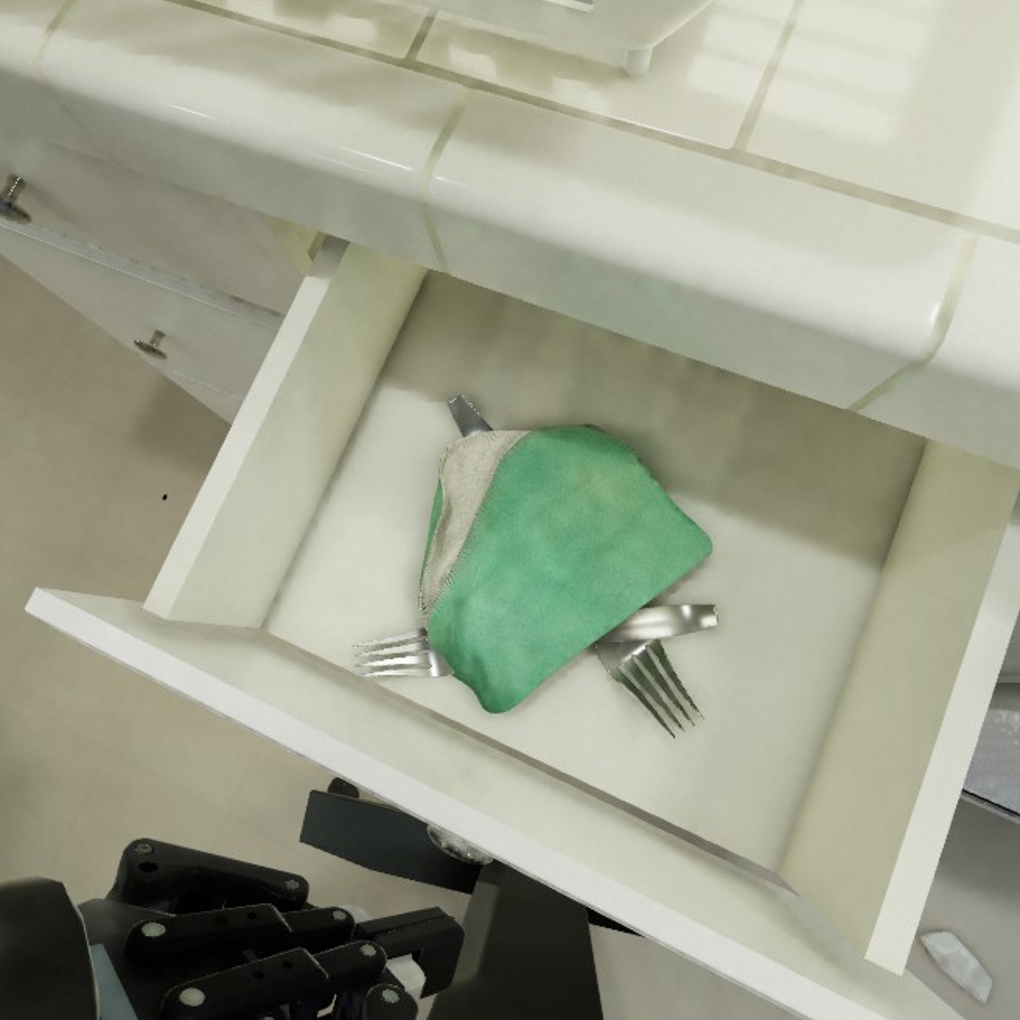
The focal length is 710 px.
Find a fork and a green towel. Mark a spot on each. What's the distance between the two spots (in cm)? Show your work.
Fork: at (608, 653), depth ~ 35.9 cm
Green towel: at (554, 579), depth ~ 34.6 cm
Difference in the image plane ~ 4.9 cm
Depth difference = 35.9 - 34.6 = 1.3 cm
Straight-line distance = sqrt(difference in the image plane**2 + depth difference**2) = sqrt(4.9**2 + 1.3**2) = 5.1 cm
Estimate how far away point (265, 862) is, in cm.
107.8
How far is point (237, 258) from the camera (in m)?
0.386
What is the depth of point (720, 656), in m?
0.355
